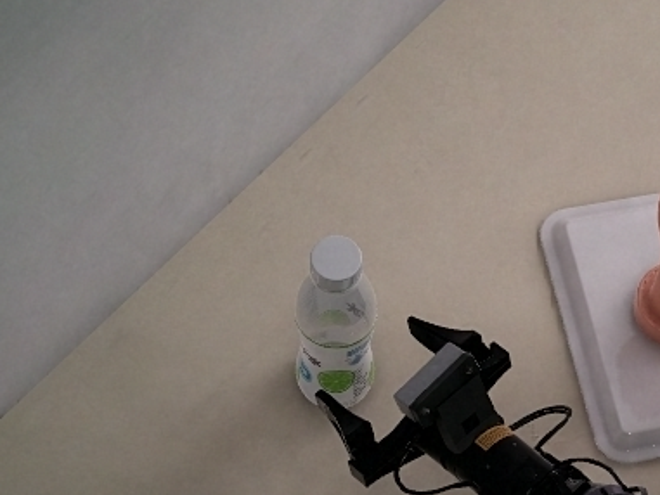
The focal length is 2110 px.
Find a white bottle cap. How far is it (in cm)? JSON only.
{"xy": [333, 258], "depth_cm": 165.0}
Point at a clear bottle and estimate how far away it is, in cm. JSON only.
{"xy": [343, 355], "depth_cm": 174.0}
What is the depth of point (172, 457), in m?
1.81
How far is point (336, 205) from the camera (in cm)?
192.9
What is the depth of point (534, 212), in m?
1.95
